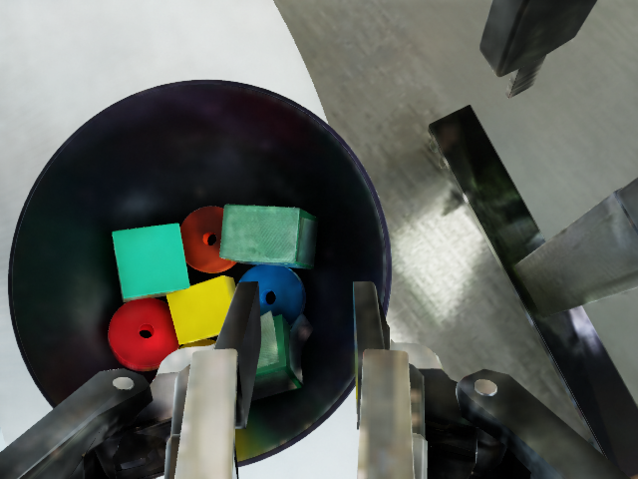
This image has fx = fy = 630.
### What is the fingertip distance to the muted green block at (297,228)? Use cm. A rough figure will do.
Around 11 centimetres, I'd say.

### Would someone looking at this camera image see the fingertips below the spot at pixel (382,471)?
No.

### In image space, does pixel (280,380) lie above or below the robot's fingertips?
In the frame, pixel (280,380) is below the robot's fingertips.

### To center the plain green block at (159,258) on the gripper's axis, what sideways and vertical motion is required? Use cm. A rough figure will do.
You'd move 7 centimetres left and 5 centimetres down.

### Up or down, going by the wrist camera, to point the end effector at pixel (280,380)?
The answer is down.

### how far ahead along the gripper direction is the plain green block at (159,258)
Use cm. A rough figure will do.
Approximately 12 centimetres.

